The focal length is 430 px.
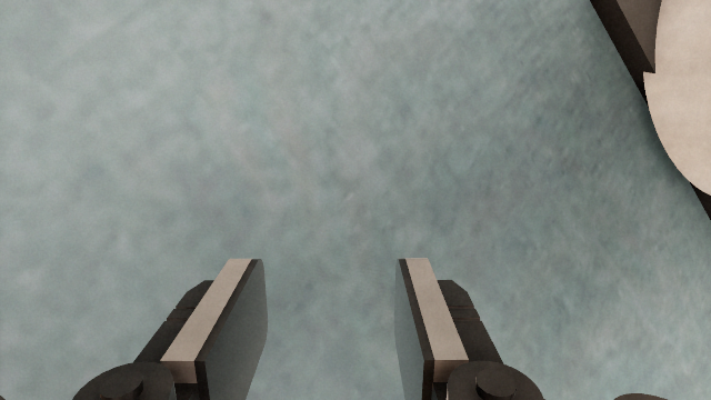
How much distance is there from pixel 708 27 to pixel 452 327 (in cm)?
21.0

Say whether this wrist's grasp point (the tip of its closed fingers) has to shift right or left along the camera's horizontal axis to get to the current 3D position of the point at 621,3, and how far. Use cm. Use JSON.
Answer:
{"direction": "right", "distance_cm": 13.1}

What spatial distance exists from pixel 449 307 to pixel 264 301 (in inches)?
1.70

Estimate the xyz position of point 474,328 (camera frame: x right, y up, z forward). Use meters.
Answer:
(0.021, -0.023, 0.077)

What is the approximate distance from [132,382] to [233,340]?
0.023m

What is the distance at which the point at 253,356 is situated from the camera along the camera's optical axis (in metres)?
0.091

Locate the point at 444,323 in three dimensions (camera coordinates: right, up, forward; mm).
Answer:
(15, -21, 72)

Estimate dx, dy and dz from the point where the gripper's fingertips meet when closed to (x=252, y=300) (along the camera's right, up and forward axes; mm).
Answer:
(-16, 3, -6)

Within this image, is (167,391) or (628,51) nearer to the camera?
(167,391)

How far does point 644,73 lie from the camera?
213 millimetres

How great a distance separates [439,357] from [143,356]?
4.7 cm

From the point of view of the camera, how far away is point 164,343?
0.073 metres

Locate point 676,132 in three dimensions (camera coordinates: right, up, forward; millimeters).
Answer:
(158, 33, 211)

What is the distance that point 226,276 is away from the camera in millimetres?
87

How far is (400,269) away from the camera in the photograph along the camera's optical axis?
0.091 m

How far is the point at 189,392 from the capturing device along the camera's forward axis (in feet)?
0.204

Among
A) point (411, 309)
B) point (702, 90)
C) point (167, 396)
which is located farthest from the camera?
point (702, 90)

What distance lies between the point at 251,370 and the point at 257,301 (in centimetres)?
1.4

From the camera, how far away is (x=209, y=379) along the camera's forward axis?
0.212 ft

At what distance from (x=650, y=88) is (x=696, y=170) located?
4.9cm

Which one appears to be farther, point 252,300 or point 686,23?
point 686,23

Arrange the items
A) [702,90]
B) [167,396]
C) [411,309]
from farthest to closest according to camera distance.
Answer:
[702,90] → [411,309] → [167,396]

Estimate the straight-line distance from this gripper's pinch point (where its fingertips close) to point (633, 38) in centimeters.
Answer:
20.5

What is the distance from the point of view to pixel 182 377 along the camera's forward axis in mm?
64

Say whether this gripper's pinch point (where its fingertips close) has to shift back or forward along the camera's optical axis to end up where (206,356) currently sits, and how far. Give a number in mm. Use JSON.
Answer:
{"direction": "back", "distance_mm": 32}

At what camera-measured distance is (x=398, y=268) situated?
95mm

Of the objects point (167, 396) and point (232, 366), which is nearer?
point (167, 396)
